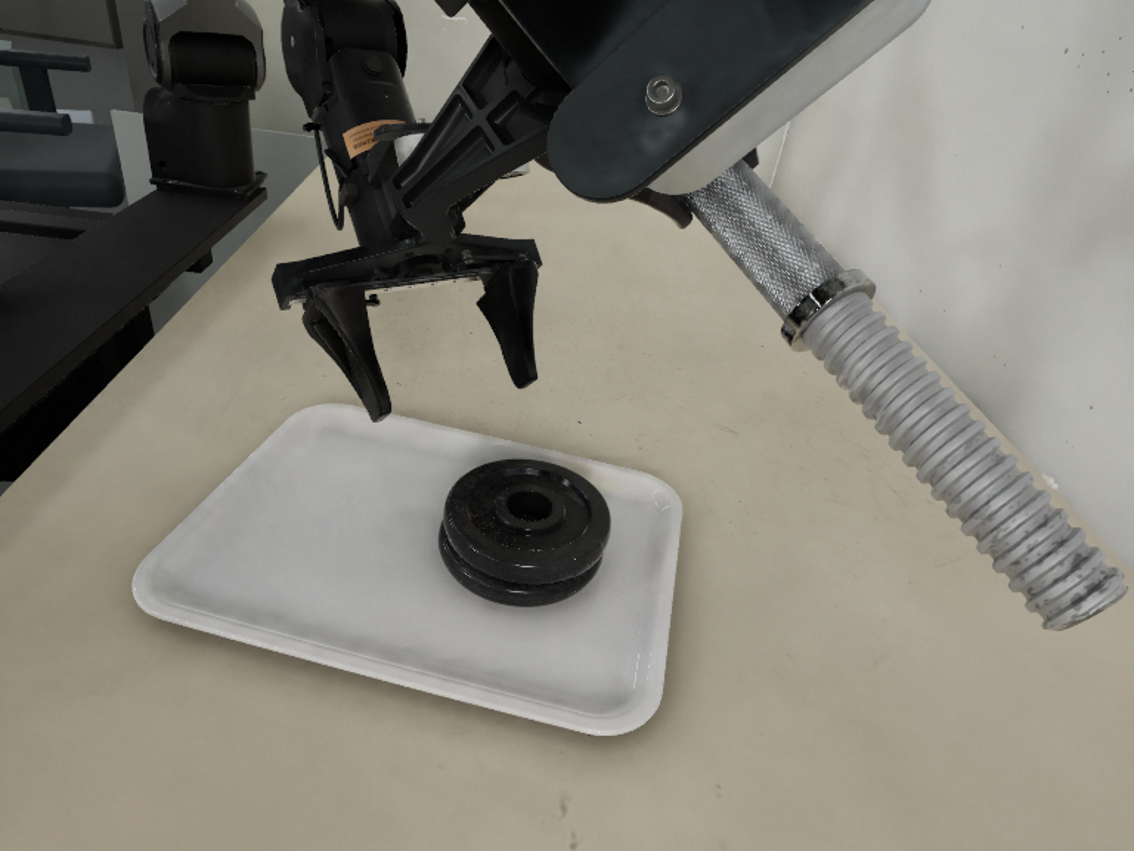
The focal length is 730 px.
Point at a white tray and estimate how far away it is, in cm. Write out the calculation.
Location: (275, 554)
Endpoints: (206, 498), (670, 617)
Size in pixels = sqrt((670 - 206)^2 + (617 - 498)^2) = 479 px
Real size ≈ 26.4 cm
Distance = focal length * real size / size in pixels = 730 * 26.4 / 479 = 40.2 cm
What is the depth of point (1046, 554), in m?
0.193
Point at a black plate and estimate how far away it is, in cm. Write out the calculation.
Location: (514, 483)
Endpoints: (442, 520), (610, 520)
Size in pixels = 610 - 442 = 168 px
Real size ≈ 9.2 cm
Distance = focal length * real size / size in pixels = 730 * 9.2 / 168 = 40.0 cm
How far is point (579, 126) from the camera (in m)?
0.143
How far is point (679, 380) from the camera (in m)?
0.627
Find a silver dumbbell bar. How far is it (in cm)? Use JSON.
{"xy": [995, 498], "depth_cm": 19.9}
